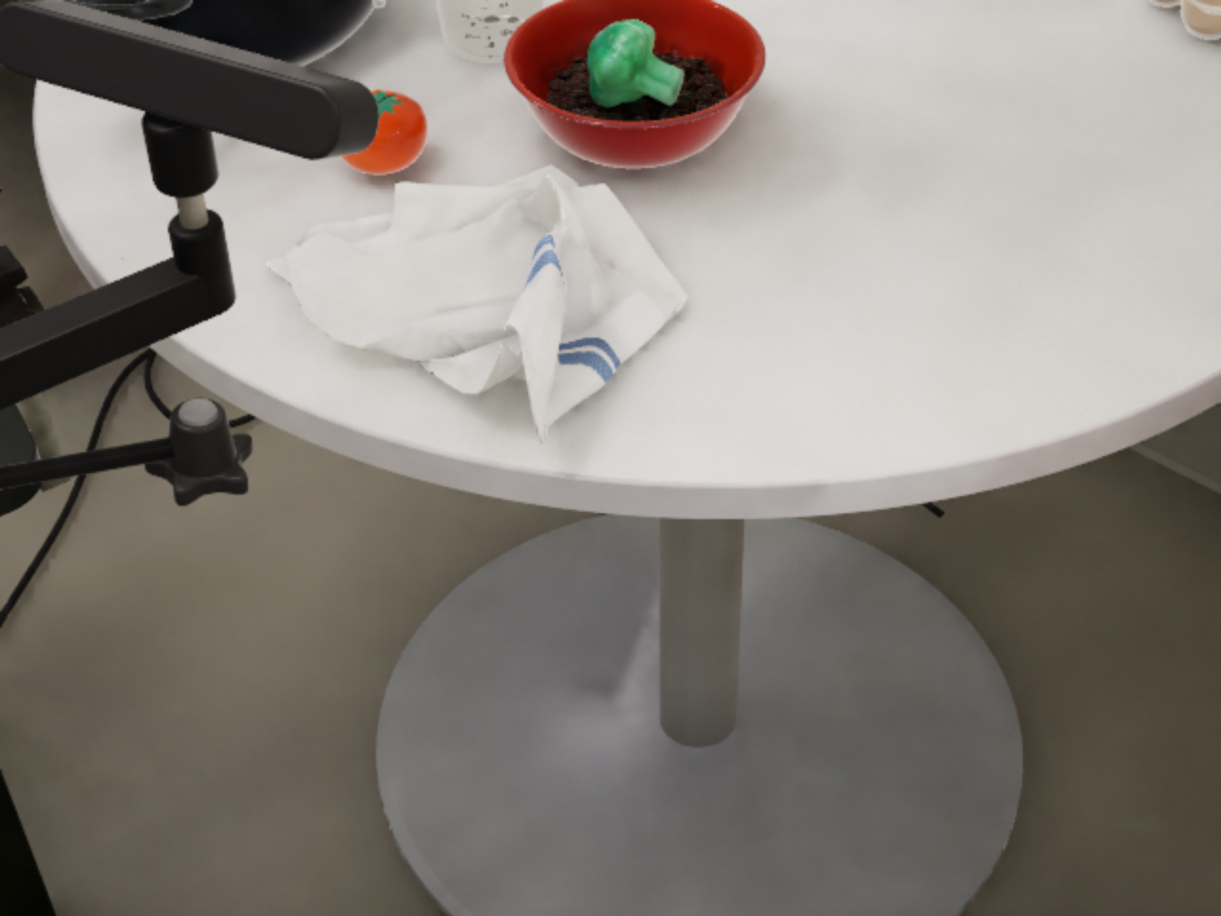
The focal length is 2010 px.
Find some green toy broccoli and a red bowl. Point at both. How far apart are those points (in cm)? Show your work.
Green toy broccoli: pixel (628, 73), depth ≈ 123.6 cm
Red bowl: pixel (558, 33), depth ≈ 130.0 cm
Difference across the image ≈ 5.9 cm
Depth difference = 130.0 - 123.6 = 6.4 cm
Straight-line distance = √(difference across the image² + depth difference²) = √(5.9² + 6.4²) = 8.7 cm
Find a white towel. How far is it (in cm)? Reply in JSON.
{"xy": [426, 292], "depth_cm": 112.1}
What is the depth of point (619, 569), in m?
2.02
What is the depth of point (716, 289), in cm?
116.6
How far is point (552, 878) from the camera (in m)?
1.75
